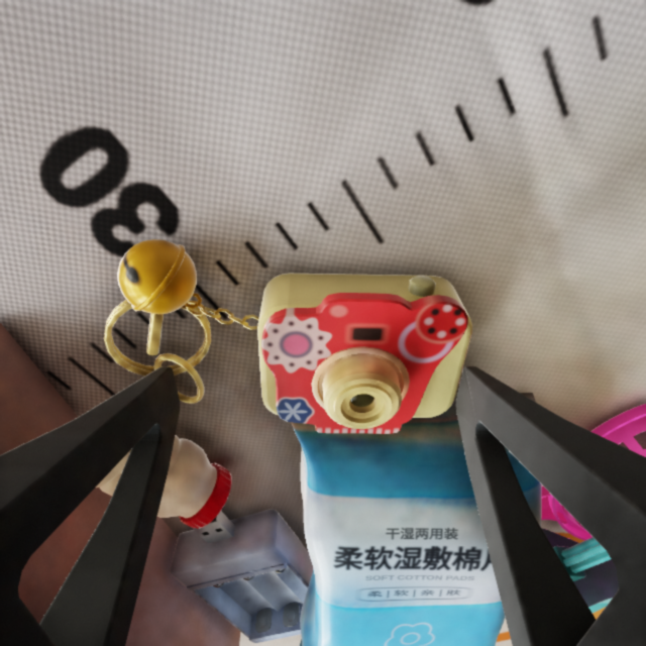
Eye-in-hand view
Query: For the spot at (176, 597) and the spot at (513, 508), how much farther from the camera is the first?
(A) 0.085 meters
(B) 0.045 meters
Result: (A)
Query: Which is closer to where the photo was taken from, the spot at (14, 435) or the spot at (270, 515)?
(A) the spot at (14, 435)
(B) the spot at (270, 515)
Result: (A)
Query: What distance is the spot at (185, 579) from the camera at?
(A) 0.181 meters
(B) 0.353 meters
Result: (A)
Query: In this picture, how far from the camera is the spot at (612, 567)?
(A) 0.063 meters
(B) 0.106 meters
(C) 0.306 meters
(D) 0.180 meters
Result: (D)
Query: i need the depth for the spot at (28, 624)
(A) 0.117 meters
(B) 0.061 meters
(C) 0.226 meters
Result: (B)
